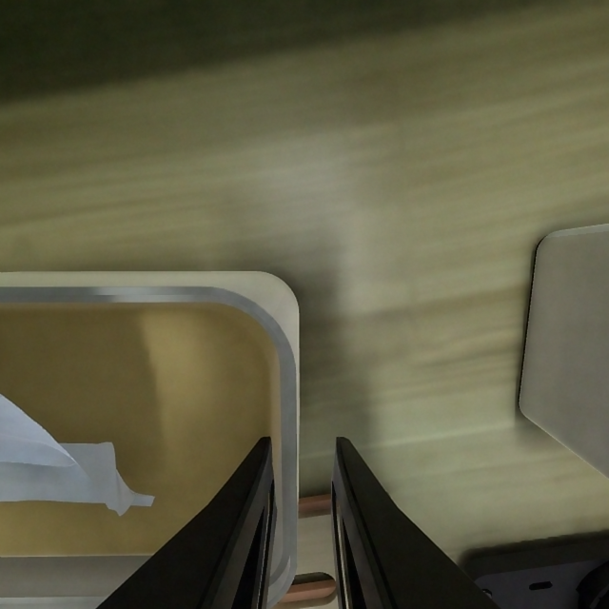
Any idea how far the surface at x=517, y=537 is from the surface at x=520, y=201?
22.8 centimetres.
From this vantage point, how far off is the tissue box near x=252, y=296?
7.7 centimetres.
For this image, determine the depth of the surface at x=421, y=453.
18.1 centimetres.
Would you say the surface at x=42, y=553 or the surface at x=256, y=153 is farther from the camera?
The surface at x=256, y=153.
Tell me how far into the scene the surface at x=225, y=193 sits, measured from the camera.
15.2 centimetres.
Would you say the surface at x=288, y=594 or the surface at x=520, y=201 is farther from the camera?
The surface at x=288, y=594.
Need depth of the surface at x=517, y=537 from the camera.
19.3 centimetres.
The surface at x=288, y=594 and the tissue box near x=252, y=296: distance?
23.1 centimetres.
